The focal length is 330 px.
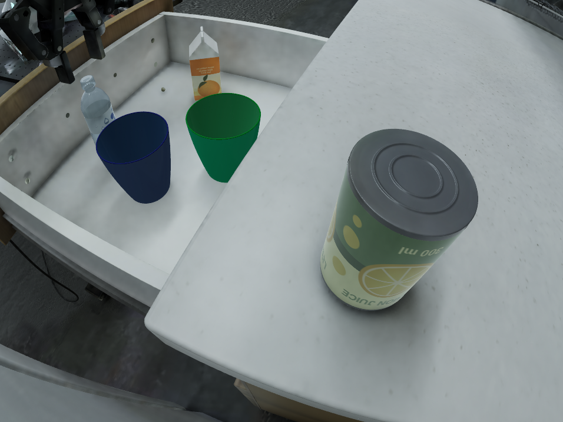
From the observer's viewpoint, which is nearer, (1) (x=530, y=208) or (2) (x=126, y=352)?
(1) (x=530, y=208)

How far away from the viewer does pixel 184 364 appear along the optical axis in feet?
2.93

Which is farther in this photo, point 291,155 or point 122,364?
point 122,364

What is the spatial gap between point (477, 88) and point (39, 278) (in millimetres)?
1364

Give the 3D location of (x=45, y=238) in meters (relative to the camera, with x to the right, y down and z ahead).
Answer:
(-0.243, 0.032, 0.282)

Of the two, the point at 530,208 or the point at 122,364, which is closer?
the point at 530,208

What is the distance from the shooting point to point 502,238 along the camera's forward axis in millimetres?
156

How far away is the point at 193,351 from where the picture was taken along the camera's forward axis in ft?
0.39

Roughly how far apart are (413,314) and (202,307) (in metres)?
0.09

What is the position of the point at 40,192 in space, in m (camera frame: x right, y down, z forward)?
(-0.313, -0.019, 0.352)

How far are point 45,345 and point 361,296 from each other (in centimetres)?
118.9

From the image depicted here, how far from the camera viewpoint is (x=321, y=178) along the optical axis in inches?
6.85

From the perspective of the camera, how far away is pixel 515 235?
0.516ft

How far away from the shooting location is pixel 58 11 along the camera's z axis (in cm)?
21.3

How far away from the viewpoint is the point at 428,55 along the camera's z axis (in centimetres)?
27.6

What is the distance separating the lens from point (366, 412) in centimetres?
10.8

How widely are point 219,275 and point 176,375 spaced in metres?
0.91
